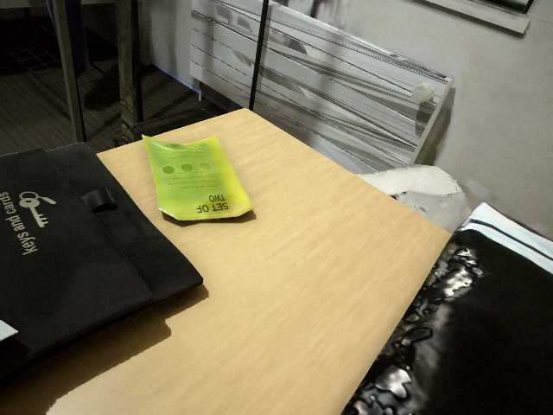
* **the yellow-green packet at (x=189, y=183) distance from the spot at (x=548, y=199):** 1250 millimetres.
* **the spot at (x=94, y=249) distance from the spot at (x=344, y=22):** 1395 millimetres.
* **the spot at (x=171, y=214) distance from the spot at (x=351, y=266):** 119 millimetres.
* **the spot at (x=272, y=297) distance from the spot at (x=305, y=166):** 140 millimetres.
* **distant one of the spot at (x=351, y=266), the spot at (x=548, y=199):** The spot at (x=548, y=199).
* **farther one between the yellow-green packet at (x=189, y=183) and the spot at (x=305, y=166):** The spot at (x=305, y=166).
